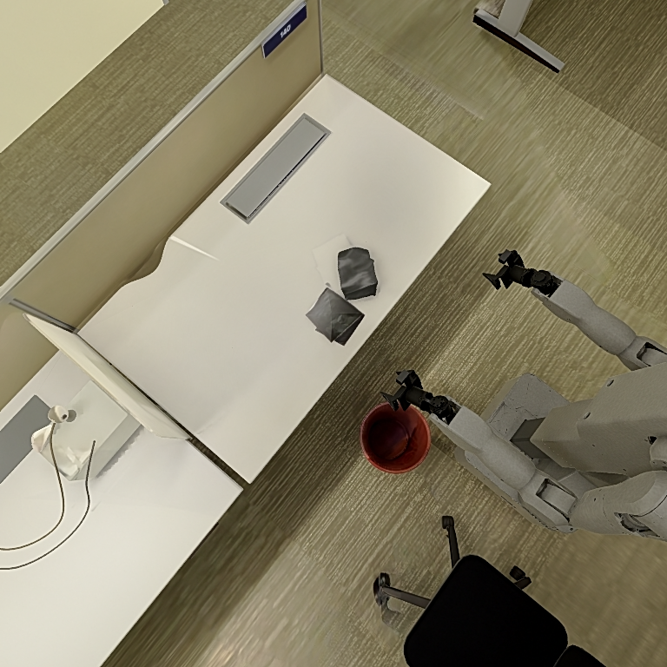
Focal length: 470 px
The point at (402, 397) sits 1.52 m from the camera.
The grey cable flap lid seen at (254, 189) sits 1.78 m from the camera.
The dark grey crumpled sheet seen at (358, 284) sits 1.64 m from the camera.
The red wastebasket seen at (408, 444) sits 2.27 m from the camera.
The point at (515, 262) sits 1.64 m from the camera.
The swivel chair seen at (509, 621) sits 1.68 m from the camera.
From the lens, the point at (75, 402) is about 1.43 m away.
